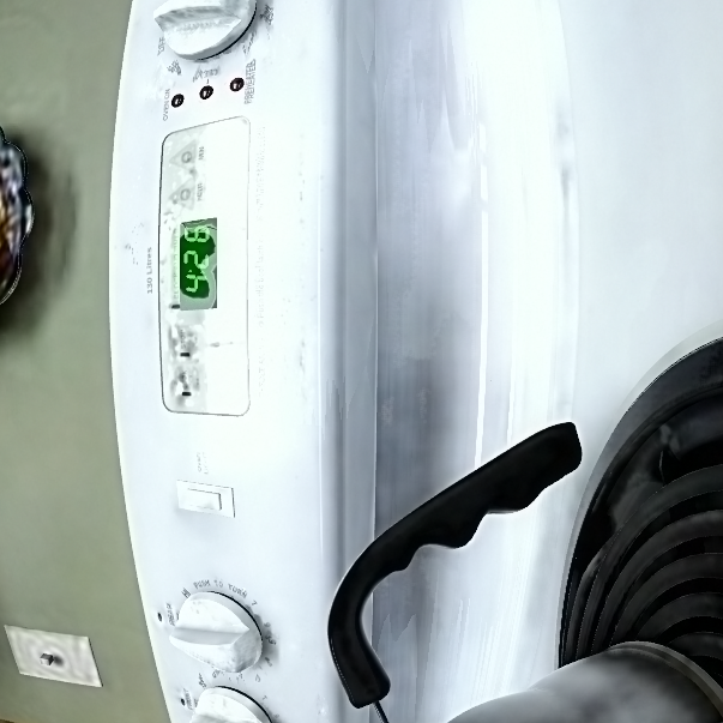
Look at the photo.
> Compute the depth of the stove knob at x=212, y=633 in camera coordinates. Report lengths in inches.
9.1
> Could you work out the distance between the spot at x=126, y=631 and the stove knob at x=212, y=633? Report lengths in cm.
25.1
